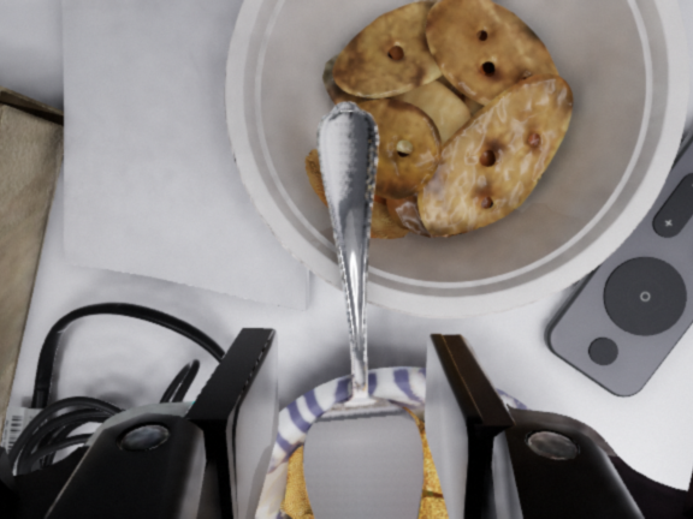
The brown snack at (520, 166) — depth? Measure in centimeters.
20.4 centimeters.
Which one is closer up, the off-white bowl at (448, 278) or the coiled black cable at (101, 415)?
The off-white bowl.
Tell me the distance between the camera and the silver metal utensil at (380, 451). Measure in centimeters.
20.0 centimeters.
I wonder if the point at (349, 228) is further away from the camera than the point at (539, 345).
Nope.
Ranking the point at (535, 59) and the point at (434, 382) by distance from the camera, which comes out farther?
The point at (535, 59).
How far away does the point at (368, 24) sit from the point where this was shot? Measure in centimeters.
20.9 centimeters.
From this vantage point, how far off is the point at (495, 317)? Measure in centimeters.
22.6 centimeters.
